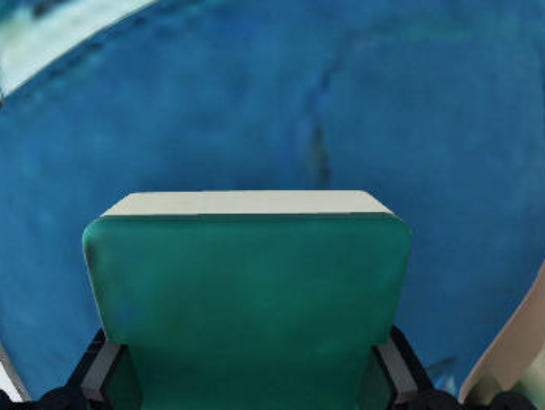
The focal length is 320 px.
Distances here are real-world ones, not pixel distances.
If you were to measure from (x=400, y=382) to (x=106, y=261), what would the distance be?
0.233 ft

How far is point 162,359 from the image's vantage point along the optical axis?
0.073 m

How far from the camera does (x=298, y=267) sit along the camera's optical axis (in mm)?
67

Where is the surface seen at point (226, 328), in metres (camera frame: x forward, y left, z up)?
(0.070, 0.010, -0.028)

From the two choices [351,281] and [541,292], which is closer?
[351,281]

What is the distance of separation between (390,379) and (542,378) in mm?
72

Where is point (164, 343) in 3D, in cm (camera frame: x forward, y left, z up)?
(7.1, 2.6, -3.4)

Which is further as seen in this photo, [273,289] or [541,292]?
[541,292]

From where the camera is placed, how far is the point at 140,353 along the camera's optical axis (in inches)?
2.83

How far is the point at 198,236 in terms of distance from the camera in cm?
6.4

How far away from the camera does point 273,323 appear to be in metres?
0.070

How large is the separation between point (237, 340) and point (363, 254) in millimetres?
35

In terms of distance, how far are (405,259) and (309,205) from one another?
0.084ft

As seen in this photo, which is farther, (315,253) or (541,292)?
(541,292)

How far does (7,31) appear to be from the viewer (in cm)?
6.8

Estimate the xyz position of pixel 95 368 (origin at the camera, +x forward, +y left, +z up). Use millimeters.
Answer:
(61, 41, -38)

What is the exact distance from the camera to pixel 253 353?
0.073 meters

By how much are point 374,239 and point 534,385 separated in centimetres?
9.2

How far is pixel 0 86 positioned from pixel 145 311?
86 millimetres

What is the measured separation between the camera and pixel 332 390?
0.078m

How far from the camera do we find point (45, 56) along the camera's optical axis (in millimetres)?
73
